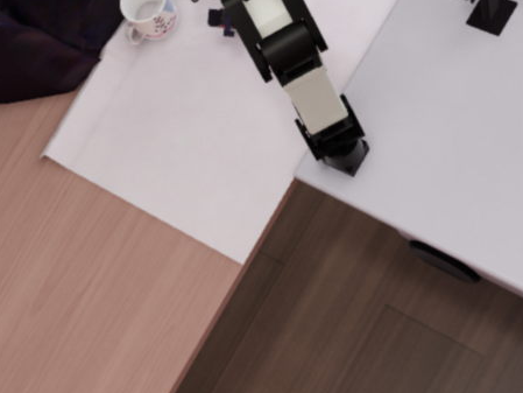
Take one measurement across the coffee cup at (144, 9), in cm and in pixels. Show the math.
Real size ~ 8.8 cm
Edge pixels: (123, 14), (173, 3)
Size in pixels = sqrt((173 - 123)**2 + (14 - 3)**2) = 51 px
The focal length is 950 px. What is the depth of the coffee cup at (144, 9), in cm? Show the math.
Distance = focal length * real size / size in pixels = 950 * 8.8 / 51 = 163.9 cm
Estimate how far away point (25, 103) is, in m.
1.752
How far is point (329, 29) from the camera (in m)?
1.569
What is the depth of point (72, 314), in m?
1.593
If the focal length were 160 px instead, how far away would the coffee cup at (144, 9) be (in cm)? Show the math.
Distance = focal length * real size / size in pixels = 160 * 8.8 / 51 = 27.6 cm
